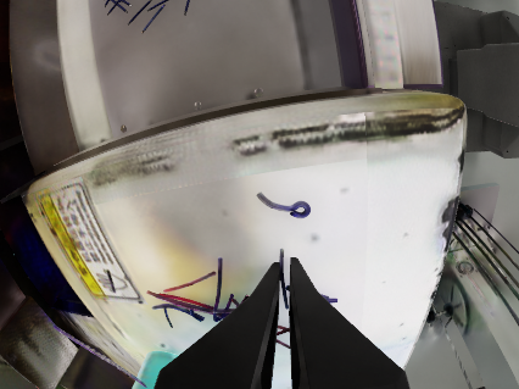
[request] What is the two-direction offset between the gripper axis and the spot at pixel (357, 6) (cm)?
[reply] 2.9 right / 11.4 up
[request] Tell me whether the spot at pixel (55, 96) sits left of the fingers.
[reply] yes
[request] Tell me the sideways distance I'd have to cover to line up with the spot at pixel (396, 43). Report lengths in cm.
[reply] 4.7 right
